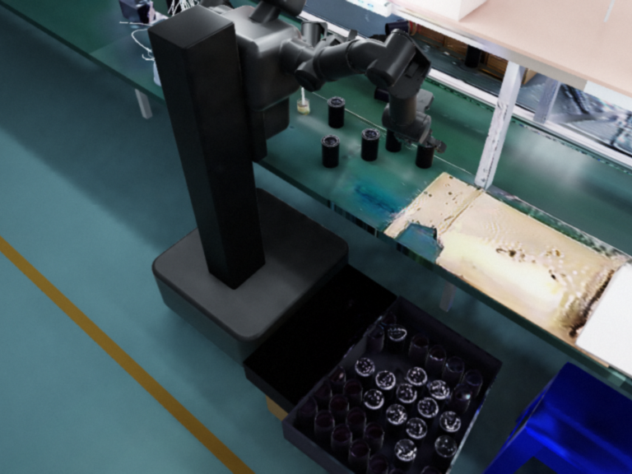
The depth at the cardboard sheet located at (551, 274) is 1.66 meters.
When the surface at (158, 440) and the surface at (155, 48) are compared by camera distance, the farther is the surface at (158, 440).
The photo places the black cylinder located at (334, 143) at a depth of 1.93 meters.
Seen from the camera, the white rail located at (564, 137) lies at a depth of 2.07 meters.
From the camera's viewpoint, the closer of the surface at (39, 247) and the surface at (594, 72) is the surface at (594, 72).
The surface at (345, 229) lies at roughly 2.81 meters from the camera.
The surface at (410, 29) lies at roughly 2.52 meters from the camera.
